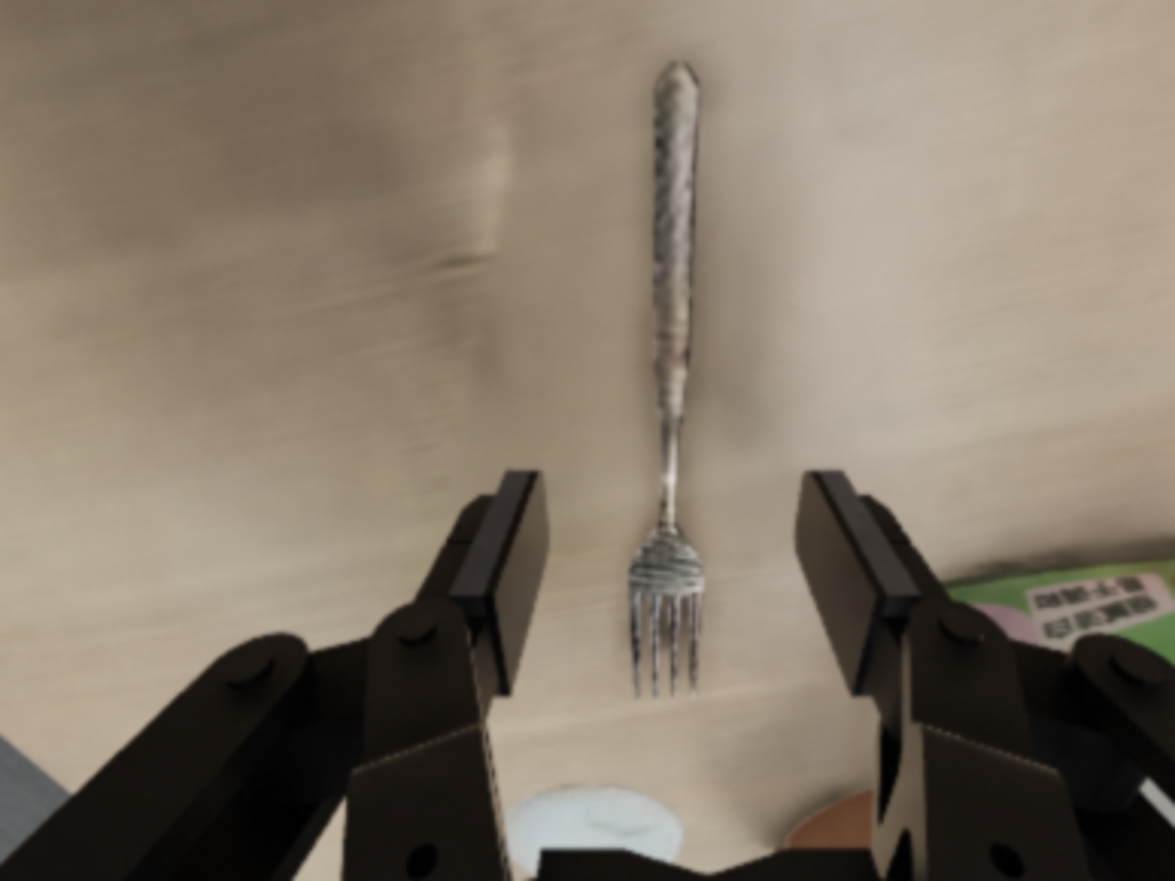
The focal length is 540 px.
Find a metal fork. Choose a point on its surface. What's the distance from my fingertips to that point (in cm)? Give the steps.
Where the fingertips would meet: pixel (673, 516), depth ~ 11.4 cm
Metal fork: pixel (669, 569), depth ~ 16.4 cm
Forward = object depth - fingertip depth = 16.4 - 11.4 = 5.0 cm
Right of the fingertips ~ 0.1 cm
Down from the fingertips ~ 2.6 cm
Total distance = sqrt(forward**2 + right**2 + down**2) = sqrt(5.0**2 + 0.1**2 + 2.6**2) = 5.6 cm
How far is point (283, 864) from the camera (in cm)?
6.5
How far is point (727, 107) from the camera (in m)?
0.11
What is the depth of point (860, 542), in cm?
8.9
